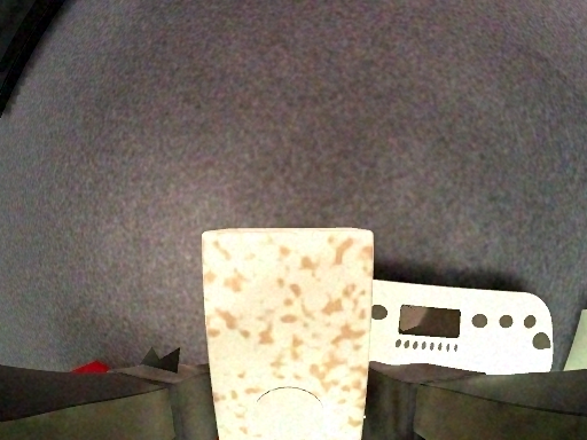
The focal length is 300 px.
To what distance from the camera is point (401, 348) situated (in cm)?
10.8

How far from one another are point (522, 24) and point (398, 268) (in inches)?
6.66

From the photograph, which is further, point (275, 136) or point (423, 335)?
point (275, 136)

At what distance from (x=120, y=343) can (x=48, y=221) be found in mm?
106

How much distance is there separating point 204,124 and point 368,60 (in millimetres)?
92

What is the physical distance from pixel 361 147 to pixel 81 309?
206 mm

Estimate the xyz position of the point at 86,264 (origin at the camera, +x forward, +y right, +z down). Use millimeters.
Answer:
(168, -137, 29)

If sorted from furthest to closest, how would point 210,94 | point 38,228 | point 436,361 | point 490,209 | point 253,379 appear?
point 38,228 → point 210,94 → point 490,209 → point 436,361 → point 253,379

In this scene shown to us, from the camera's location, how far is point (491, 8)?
4.90 inches

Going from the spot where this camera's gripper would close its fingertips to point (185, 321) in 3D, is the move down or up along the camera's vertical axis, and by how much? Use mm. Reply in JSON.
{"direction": "down", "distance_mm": 18}

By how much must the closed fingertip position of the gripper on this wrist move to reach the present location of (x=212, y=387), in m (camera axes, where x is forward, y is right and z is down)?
(-0.018, -0.015, -0.005)

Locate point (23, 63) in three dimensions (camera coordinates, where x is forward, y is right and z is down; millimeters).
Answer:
(188, -268, -155)

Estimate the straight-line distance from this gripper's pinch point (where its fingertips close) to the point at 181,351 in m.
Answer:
0.11

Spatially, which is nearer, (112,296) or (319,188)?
(319,188)

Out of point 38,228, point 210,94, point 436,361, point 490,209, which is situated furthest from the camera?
point 38,228

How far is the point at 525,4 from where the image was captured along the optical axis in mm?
119

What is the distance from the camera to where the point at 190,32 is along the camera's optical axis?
15.4 cm

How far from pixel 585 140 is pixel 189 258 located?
24.0 cm

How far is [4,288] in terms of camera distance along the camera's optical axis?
19.1 centimetres

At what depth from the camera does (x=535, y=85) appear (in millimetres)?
122

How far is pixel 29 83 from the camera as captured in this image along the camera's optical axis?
0.18 metres

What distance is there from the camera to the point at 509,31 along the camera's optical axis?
12.3 cm

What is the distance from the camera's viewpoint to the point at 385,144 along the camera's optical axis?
138 mm

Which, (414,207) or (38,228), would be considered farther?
(38,228)

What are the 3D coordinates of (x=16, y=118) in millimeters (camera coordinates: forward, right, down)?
(186, -253, -93)

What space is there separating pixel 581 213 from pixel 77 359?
35.0 cm

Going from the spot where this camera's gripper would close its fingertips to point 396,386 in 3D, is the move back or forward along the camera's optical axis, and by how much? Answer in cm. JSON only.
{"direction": "back", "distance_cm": 2.6}
